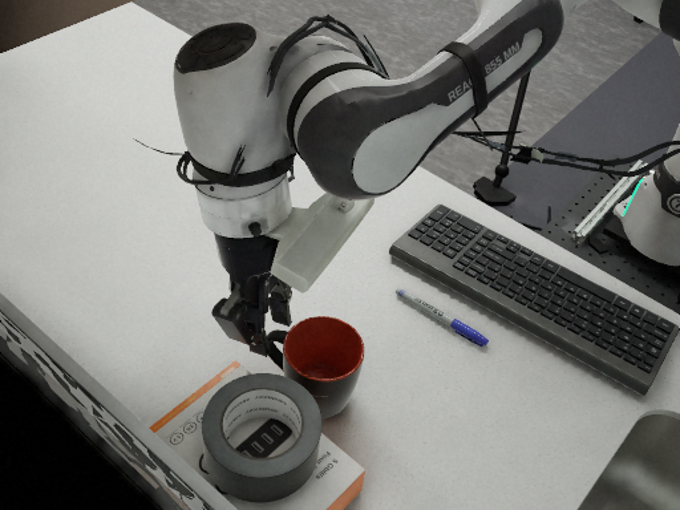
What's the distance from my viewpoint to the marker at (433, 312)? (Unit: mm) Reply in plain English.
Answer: The picture puts the marker at (433, 312) at a depth of 968 mm.
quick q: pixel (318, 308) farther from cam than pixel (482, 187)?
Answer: no
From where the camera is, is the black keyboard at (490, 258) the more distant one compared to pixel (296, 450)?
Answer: yes
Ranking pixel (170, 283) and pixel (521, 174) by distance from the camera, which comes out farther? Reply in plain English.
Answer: For pixel (170, 283) versus pixel (521, 174), the deeper object is pixel (521, 174).
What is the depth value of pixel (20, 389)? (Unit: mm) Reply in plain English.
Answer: Pixel (20, 389) is at a depth of 1101 mm.
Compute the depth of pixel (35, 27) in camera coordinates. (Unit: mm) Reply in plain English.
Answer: From the viewpoint of this photo, pixel (35, 27) is 445 mm away.
